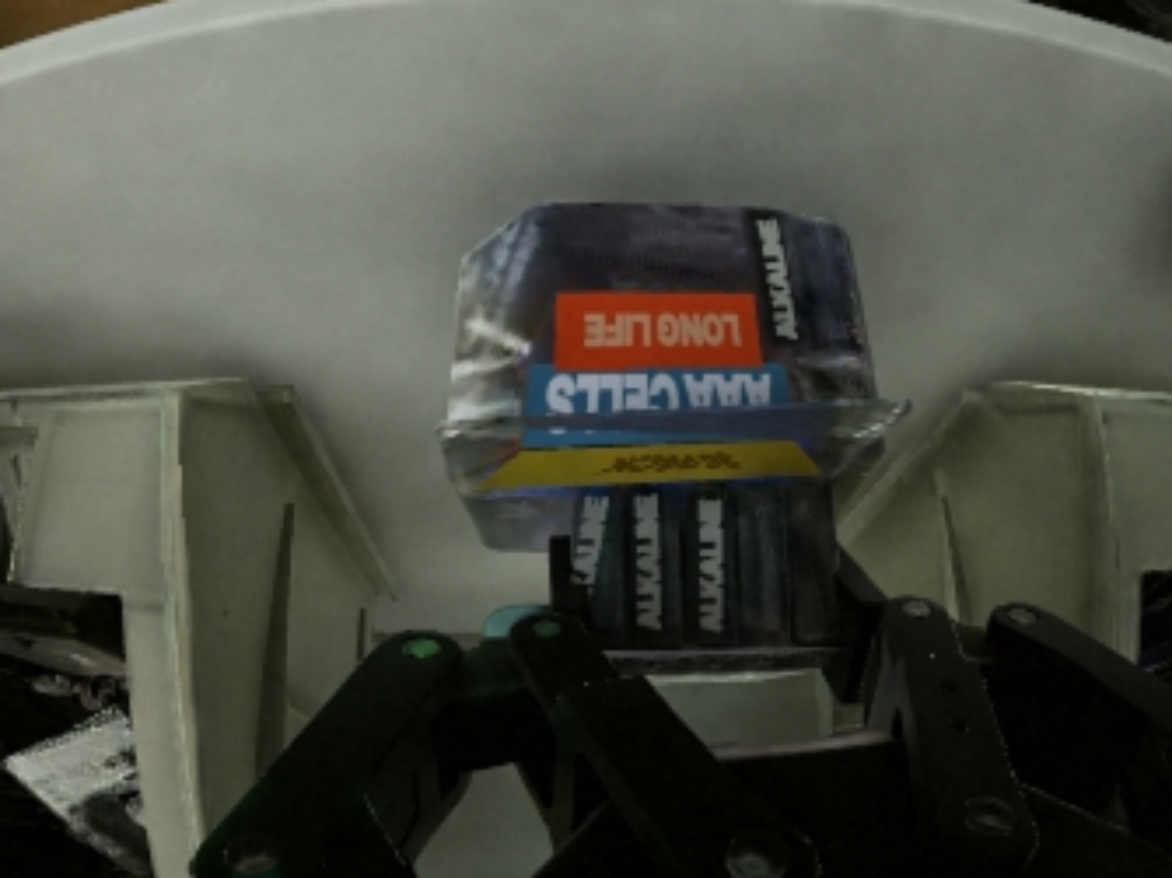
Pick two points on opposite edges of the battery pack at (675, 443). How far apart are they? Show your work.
Physical size ≈ 8.9 cm
Opposite edges: (675, 202), (675, 682)
Size in pixels = 682 - 202 = 480 px
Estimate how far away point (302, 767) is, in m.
0.081
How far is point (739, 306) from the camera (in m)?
0.123
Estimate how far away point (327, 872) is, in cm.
6.6
